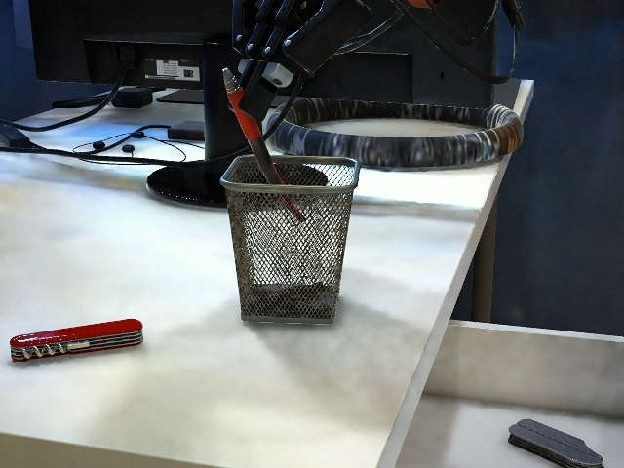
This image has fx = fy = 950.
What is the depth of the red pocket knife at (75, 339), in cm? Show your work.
Actual size ≈ 8.9 cm
Endpoints: (10, 349), (143, 330)
Size in the image = √((143 − 10)² + (349 − 330)²) = 134 px
Distance = focal length × actual size / size in the image = 950 × 8.9 / 134 = 63.1 cm
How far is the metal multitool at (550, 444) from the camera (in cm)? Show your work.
Actual size ≈ 8.5 cm
Endpoints: (509, 428), (602, 465)
Size in the image = √((602 − 509)² + (465 − 428)²) = 100 px
Distance = focal length × actual size / size in the image = 950 × 8.5 / 100 = 80.8 cm
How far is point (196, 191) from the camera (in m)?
1.03
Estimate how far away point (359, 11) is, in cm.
62.4
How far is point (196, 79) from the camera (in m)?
1.09
